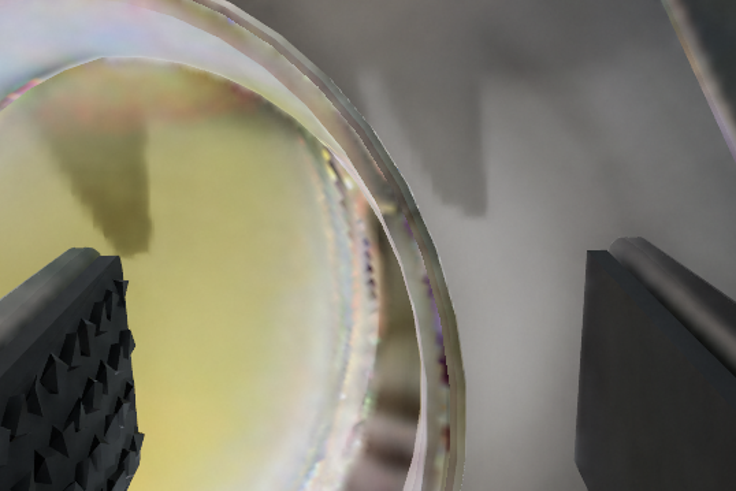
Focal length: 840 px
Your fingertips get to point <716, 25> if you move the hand five centimetres to the right, three centimetres up and five centimetres forward.
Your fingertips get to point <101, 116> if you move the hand four centimetres to the left, two centimetres up and five centimetres forward.
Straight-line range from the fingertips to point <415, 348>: three centimetres.
